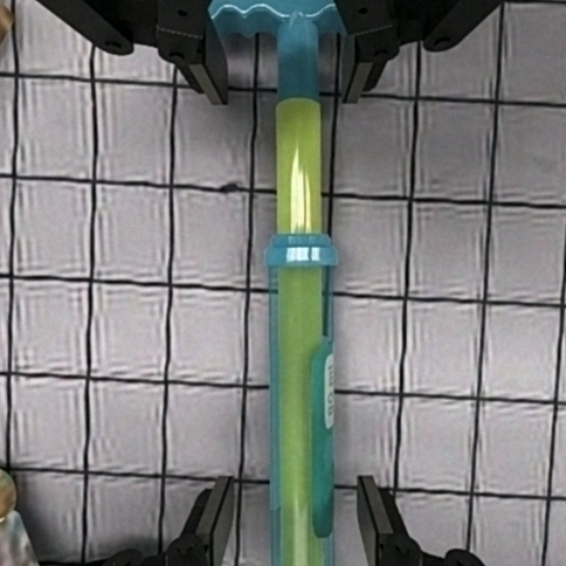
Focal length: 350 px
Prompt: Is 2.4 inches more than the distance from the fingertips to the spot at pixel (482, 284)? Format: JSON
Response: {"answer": false}

